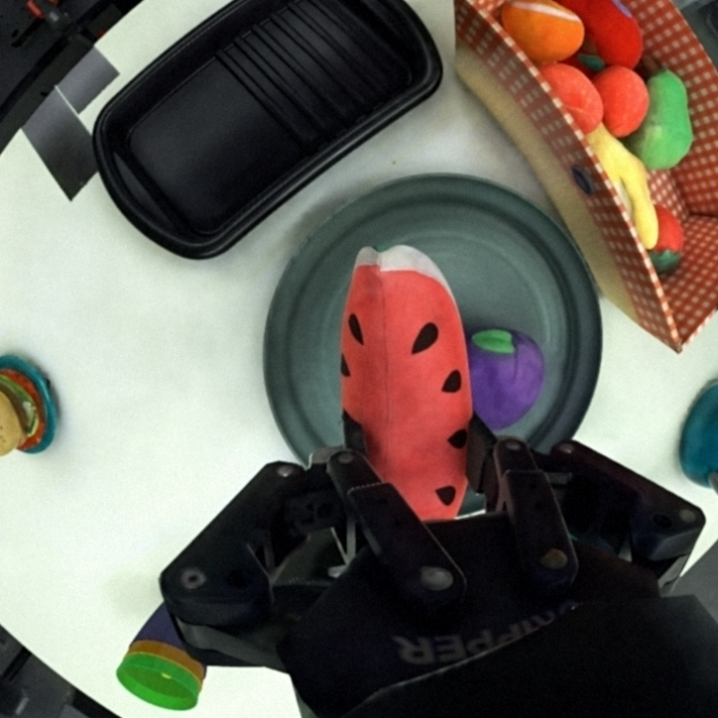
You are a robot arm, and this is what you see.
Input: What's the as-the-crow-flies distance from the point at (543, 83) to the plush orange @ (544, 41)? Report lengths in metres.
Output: ~0.05 meters
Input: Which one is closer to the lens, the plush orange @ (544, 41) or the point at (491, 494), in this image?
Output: The point at (491, 494)
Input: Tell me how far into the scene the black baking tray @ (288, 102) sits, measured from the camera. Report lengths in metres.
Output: ~0.25 meters
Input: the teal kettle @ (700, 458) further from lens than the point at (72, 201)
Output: Yes
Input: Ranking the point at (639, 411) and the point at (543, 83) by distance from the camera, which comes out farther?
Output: The point at (639, 411)
